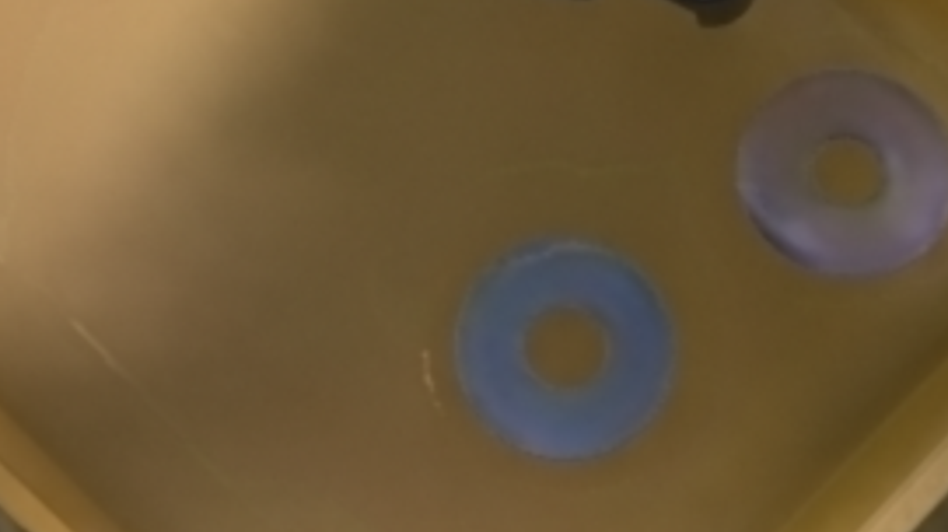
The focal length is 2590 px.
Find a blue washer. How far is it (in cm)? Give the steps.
Pixel: (613, 411)
Edge pixels: (564, 238), (564, 461)
Size in the image = 461 - 238 = 223 px
Actual size ~ 3.4 cm
Depth = focal length * actual size / size in the image = 2590 * 3.4 / 223 = 39.5 cm
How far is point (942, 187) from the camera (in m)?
0.380
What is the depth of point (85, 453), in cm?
37.7
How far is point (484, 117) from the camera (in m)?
0.391
